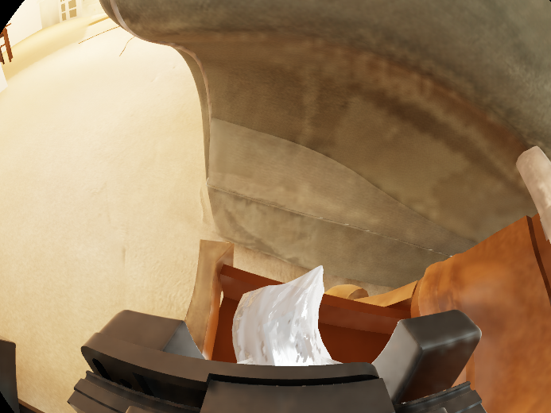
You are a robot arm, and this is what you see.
point 490,310 z distance from camera: 80 millimeters
point 441,165 z distance from camera: 256 millimeters
point 64,205 z distance from camera: 542 millimeters
point 300,99 z distance from camera: 249 millimeters
point 405,258 z distance from camera: 527 millimeters
point 43,296 z distance from camera: 379 millimeters
point 490,310 → point 405,258 length: 503 millimeters
